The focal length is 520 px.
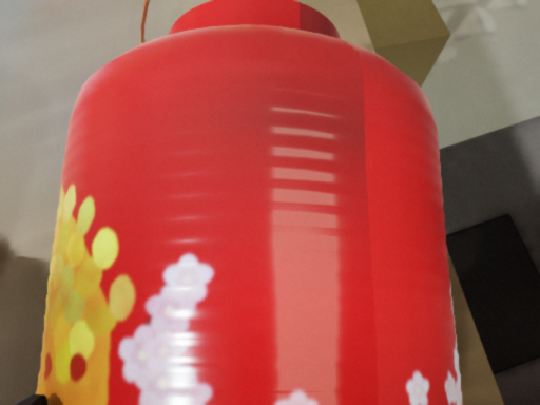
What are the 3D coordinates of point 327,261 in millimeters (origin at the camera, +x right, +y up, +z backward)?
(11, -11, -100)

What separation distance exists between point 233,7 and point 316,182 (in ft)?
0.217

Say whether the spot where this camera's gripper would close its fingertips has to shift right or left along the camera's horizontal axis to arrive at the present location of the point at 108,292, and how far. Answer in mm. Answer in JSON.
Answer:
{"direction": "left", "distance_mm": 28}

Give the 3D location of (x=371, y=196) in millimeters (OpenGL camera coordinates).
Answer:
(21, 1, -108)

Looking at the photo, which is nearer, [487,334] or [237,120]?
[237,120]

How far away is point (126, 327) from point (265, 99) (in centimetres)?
5.2

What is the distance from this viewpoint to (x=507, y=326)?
2.386 feet

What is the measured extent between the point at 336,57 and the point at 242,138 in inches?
1.16

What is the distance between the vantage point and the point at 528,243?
2.522ft

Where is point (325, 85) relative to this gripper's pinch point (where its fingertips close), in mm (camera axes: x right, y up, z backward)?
(15, 71, -1)

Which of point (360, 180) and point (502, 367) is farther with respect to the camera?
point (502, 367)

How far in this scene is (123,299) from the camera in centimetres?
10.1

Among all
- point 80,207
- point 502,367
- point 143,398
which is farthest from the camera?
point 502,367

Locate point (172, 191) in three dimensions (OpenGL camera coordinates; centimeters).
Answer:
(-1.9, 0.2, -10.3)

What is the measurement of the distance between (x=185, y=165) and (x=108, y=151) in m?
0.021

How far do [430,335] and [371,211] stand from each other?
2.9cm

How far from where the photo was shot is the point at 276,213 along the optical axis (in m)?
0.100

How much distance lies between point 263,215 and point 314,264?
0.044ft

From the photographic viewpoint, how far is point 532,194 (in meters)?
0.790

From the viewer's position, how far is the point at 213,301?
0.096 m

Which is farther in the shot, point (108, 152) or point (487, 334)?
point (487, 334)

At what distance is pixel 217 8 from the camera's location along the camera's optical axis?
14.5 centimetres

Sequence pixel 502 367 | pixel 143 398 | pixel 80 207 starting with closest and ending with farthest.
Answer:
pixel 143 398, pixel 80 207, pixel 502 367

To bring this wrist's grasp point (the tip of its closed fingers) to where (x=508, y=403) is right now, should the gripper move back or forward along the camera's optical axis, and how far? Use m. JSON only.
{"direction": "forward", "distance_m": 0.595}

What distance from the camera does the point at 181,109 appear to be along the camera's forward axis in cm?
10.7

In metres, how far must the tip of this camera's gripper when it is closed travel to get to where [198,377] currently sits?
0.025

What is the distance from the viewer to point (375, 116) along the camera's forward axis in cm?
11.5
